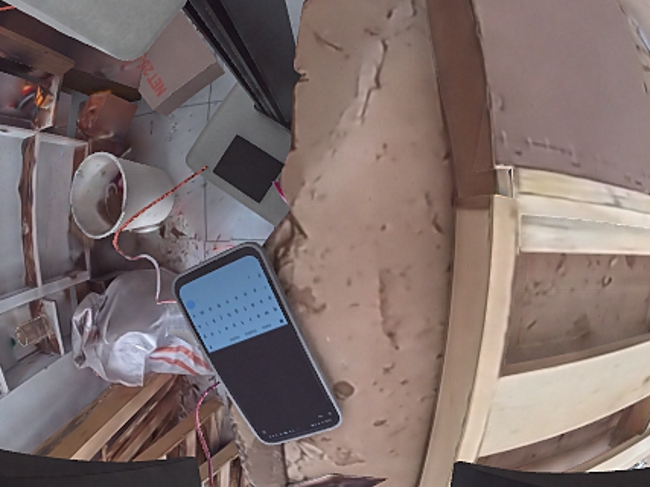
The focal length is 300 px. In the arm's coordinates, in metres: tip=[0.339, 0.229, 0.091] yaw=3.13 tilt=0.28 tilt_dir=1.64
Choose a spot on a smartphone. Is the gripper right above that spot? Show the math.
Smartphone: at (256, 318)
Spot straight below the gripper: (327, 328)
Offset right in the image ≈ -0.053 m
Offset up in the image ≈ 0.011 m
Image right, in the arm's axes = (cos(yaw), sin(yaw)) = (cos(3.13), sin(3.13)) = (-1.000, 0.012)
Image up, in the arm's axes = (-sin(yaw), cos(yaw)) = (-0.012, -1.000)
Move = offset right × image right + offset up × image up = -0.053 × (-1.000, 0.012) + 0.011 × (-0.012, -1.000) = (0.053, -0.012) m
Target = tip + move = (0.339, 0.229) + (0.053, -0.012) = (0.392, 0.217) m
Distance to move = √(0.053² + (-0.012)²) = 0.054 m
Lined up (within 0.02 m)? 0.054 ≥ 0.02, so no
